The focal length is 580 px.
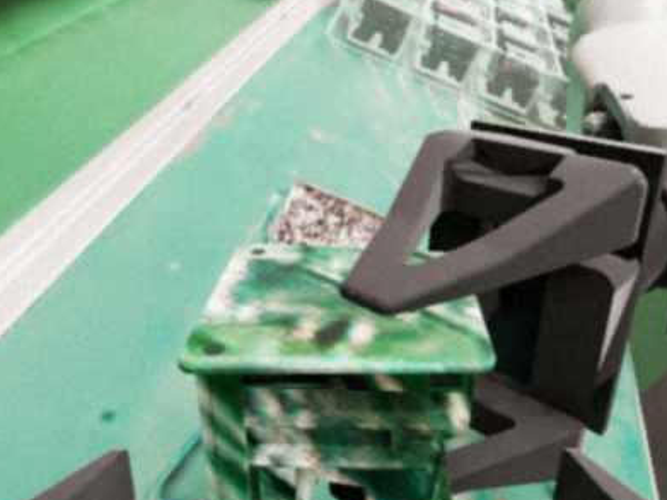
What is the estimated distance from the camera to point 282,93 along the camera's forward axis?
583 mm

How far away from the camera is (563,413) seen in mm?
182

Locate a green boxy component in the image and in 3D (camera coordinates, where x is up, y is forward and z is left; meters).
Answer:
[314,391], at (-0.029, 0.121, 0.004)

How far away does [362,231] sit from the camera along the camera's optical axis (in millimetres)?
446

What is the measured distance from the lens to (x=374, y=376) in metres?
0.112

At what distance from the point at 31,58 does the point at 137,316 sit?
285mm

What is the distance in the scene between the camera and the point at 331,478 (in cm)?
13.1

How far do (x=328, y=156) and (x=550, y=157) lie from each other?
0.384m

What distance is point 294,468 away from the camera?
12.6 centimetres

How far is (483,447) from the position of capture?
16.7cm

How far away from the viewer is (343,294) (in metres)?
0.128

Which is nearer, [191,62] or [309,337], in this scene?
[309,337]

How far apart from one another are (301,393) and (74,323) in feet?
0.833

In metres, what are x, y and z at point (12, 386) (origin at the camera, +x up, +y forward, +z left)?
(-0.067, 0.301, 0.158)

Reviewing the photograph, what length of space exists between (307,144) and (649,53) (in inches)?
11.72

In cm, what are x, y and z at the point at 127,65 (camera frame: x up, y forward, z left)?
(16.8, 53.8, 18.6)

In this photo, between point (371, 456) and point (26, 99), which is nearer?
point (371, 456)

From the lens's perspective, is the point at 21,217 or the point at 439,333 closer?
the point at 439,333
